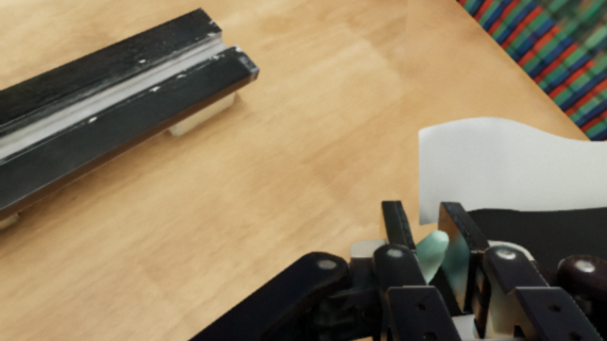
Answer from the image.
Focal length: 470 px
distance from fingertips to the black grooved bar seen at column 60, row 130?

9.0 in

